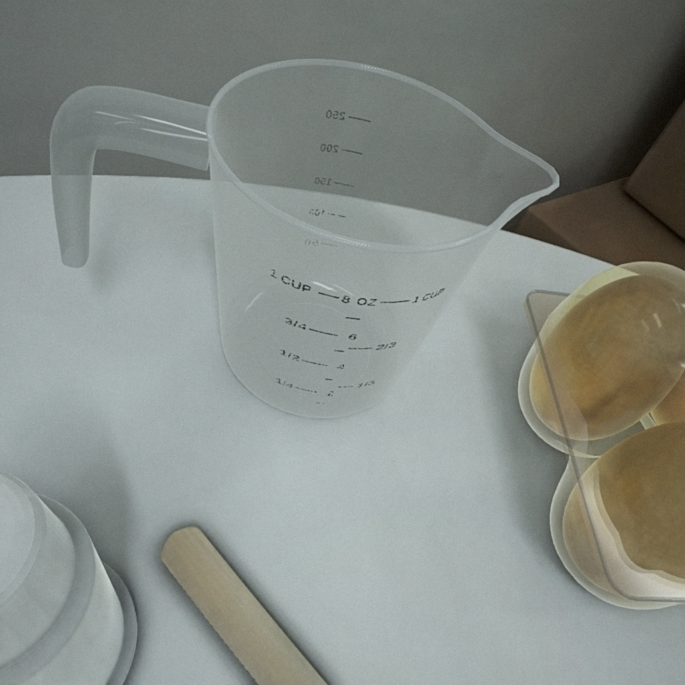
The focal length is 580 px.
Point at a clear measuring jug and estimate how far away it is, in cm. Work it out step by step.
Pixel: (317, 316)
Edge pixels: (120, 87), (444, 308)
Apparent size = sqrt((444 - 120)^2 + (308 - 87)^2) = 392 px
Physical size: about 9.6 cm
Distance = focal length * physical size / apparent size = 580 * 9.6 / 392 = 14.2 cm
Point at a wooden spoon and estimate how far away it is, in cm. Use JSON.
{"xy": [223, 605], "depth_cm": 15.1}
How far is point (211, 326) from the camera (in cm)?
21.3
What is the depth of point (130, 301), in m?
0.212
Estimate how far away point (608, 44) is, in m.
0.610
